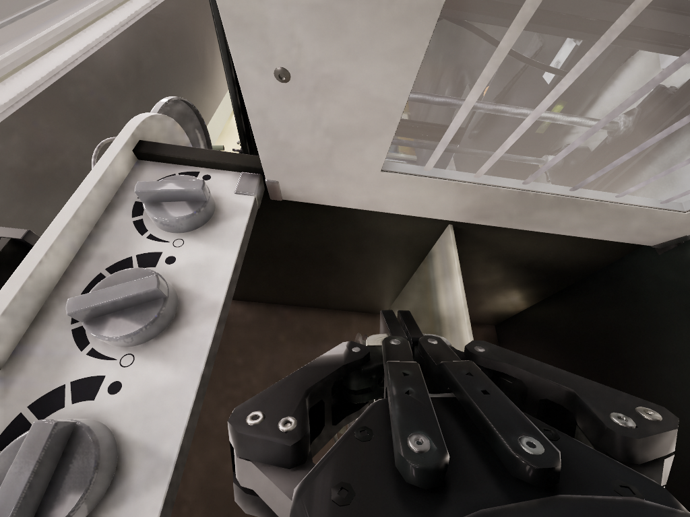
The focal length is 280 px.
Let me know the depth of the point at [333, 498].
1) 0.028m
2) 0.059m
2
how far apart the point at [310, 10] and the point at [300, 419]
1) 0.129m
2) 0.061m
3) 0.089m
1
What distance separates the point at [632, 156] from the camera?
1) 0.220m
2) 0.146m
2
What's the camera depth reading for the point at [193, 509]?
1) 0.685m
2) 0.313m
2
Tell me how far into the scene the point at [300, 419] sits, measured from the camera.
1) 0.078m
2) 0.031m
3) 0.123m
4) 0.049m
1
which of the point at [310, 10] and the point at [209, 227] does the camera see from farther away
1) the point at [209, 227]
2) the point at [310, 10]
1
